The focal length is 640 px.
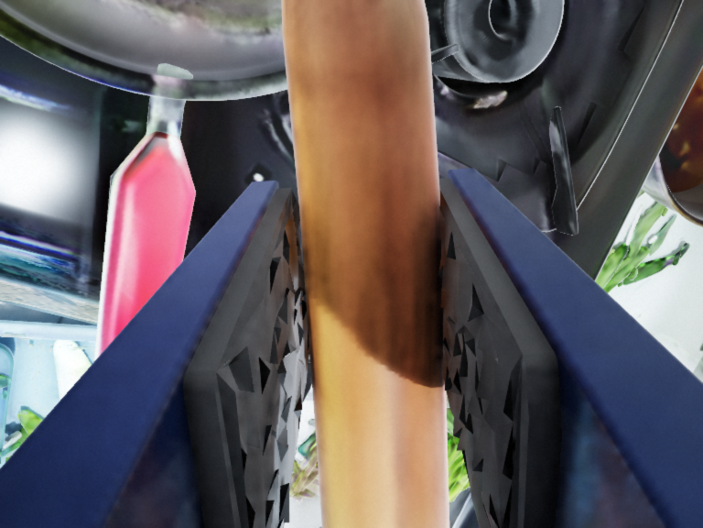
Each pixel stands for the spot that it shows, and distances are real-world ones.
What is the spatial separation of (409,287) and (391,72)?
2.4cm

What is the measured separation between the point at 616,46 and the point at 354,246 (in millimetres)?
326

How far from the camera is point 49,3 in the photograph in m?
0.17

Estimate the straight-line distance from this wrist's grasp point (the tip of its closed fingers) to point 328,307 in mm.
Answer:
16

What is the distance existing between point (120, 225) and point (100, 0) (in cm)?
6.2

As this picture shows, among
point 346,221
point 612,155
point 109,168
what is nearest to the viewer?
point 346,221

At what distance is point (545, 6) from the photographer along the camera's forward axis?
31.1 cm

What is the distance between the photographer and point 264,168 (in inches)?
10.96

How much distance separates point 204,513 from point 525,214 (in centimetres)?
32.1

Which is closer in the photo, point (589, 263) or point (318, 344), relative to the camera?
point (318, 344)

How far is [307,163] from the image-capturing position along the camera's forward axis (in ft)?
0.23

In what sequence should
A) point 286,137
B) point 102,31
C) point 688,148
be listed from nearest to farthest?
point 102,31 < point 286,137 < point 688,148

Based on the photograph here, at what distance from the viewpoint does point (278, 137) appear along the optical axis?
0.906 ft

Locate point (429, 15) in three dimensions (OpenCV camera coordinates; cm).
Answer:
(3.8, -12.0, 31.0)

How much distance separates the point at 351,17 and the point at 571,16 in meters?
0.32

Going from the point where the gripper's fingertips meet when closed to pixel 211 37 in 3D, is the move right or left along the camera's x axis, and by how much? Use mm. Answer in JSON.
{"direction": "left", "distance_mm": 44}

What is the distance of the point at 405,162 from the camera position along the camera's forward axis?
69 mm

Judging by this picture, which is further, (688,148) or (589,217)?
(688,148)

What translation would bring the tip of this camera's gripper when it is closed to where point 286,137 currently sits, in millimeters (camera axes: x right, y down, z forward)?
(-31, -55, 187)

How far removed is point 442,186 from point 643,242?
21.64 inches

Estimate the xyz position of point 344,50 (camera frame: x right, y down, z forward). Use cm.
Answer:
(-0.1, -2.1, 6.4)

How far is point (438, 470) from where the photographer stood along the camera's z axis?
86mm

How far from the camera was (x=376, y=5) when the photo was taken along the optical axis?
0.06m

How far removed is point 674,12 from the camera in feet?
1.11

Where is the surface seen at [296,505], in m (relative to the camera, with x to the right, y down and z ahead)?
(-0.043, 0.189, 0.504)

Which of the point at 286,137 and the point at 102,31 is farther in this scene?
the point at 286,137

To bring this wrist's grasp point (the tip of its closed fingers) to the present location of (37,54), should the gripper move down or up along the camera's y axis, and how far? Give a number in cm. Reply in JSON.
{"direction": "up", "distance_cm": 5.1}
